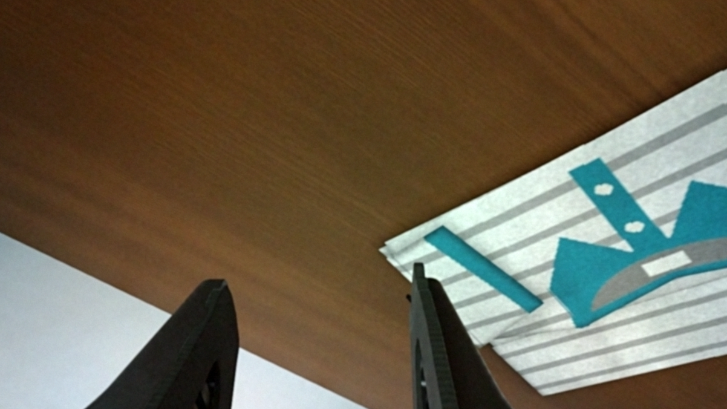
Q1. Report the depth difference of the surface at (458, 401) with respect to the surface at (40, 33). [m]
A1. -0.249 meters.

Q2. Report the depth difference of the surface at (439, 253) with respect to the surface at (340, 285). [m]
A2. -0.064 meters.

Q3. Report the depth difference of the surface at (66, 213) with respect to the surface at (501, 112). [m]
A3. 0.130 meters.

